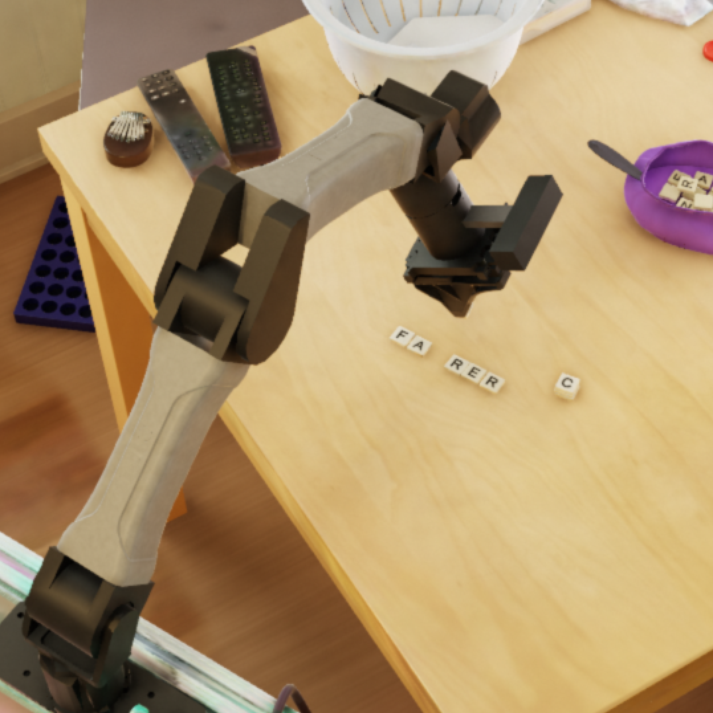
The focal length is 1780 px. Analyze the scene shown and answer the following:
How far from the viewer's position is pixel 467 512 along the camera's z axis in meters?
1.632

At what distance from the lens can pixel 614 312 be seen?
177.1 cm

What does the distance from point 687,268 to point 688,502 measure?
0.933 feet

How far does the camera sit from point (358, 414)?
1.703 m

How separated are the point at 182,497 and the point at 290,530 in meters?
0.159

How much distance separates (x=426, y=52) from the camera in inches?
69.93

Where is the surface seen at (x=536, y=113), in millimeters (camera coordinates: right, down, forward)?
(196, -265, 1943)

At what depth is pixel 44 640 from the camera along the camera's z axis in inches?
56.07

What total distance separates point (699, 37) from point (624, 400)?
521 mm

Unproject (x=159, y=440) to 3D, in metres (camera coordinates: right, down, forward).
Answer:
(-0.150, 0.064, 1.355)

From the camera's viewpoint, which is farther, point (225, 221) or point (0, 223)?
point (0, 223)

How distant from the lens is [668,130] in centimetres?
192.2

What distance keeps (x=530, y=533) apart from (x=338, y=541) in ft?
0.576

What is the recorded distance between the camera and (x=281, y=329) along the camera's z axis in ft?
4.494

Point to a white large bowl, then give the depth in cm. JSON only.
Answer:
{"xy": [488, 56], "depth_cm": 182.8}

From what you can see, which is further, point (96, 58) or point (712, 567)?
point (96, 58)

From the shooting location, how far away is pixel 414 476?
1.658 meters
